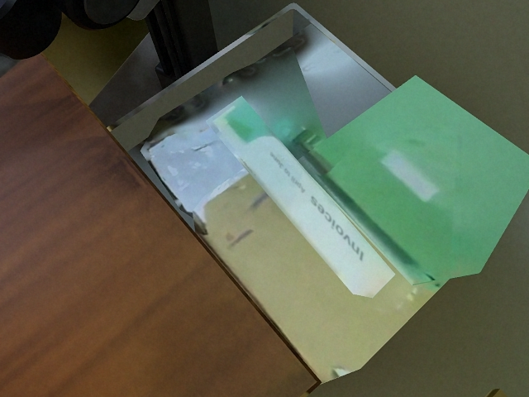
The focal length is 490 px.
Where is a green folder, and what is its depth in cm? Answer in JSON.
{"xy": [442, 179], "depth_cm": 57.5}
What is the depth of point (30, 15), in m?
0.313
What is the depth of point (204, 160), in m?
0.609
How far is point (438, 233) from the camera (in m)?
0.545
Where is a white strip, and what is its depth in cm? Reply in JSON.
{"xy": [293, 179], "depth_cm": 56.4}
